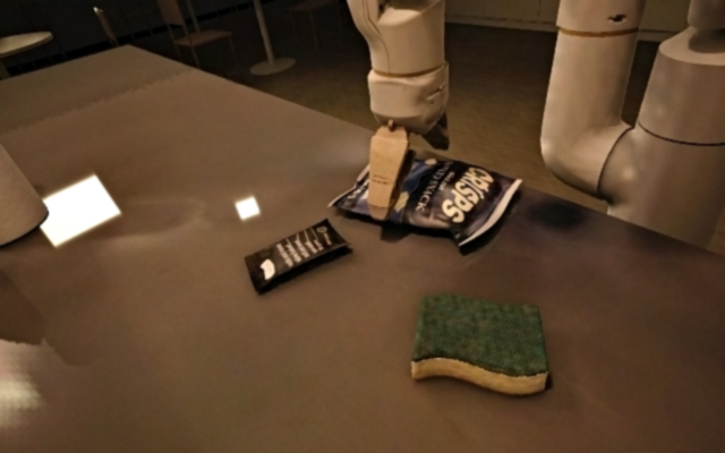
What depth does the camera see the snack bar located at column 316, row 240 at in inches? 20.1 in
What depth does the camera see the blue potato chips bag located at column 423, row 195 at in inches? 20.6 in
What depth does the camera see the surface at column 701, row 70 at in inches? 20.3 in
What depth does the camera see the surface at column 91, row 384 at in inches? 16.0 in
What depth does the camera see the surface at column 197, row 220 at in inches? 24.0 in
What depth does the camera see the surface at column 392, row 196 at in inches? 18.8 in
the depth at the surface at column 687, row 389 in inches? 12.9 in
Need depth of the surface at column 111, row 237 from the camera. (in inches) 23.8 in
